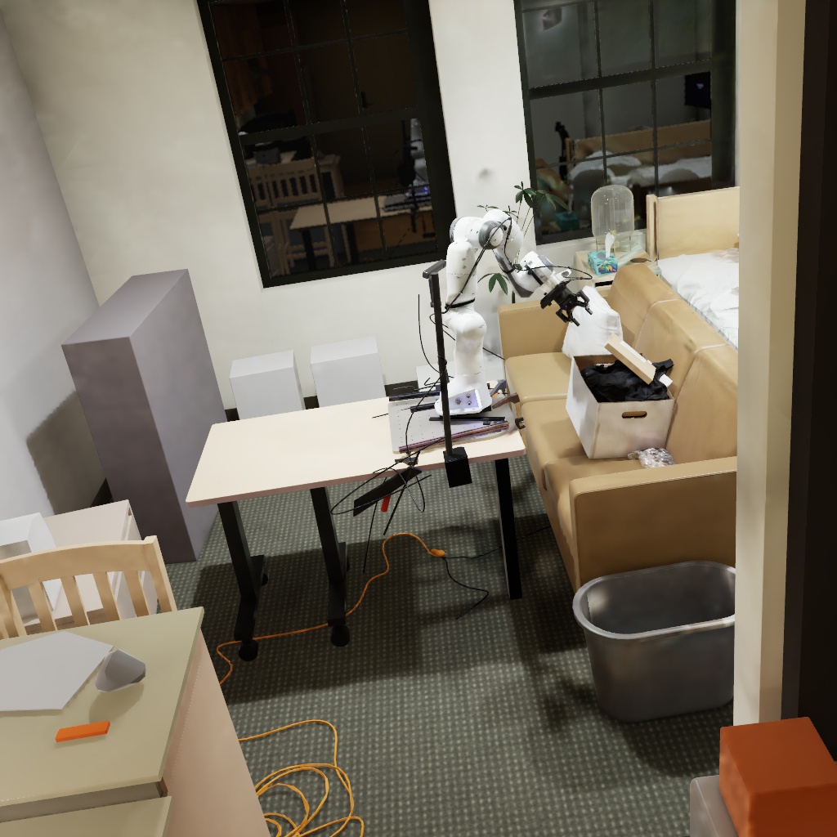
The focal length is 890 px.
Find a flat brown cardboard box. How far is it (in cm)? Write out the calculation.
Location: (637, 367)
Edge pixels: (608, 339), (653, 377)
Apparent span = sqrt((653 - 608)^2 + (377 - 339)^2) = 59 px
Real span: about 23.8 cm
Depth = focal length * real span / apparent span = 890 * 23.8 / 59 = 359.0 cm
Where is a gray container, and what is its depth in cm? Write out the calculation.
Location: (644, 642)
Edge pixels: (650, 568), (675, 715)
Apparent span = sqrt((675 - 650)^2 + (715 - 568)^2) = 149 px
Real span: about 48.9 cm
Depth = focal length * real span / apparent span = 890 * 48.9 / 149 = 292.1 cm
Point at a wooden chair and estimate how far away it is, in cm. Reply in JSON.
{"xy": [161, 579], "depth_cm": 238.8}
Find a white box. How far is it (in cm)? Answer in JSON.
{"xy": [615, 432], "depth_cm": 355.0}
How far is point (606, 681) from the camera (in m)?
2.905
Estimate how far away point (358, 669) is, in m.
3.379
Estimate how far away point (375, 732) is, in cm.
307.8
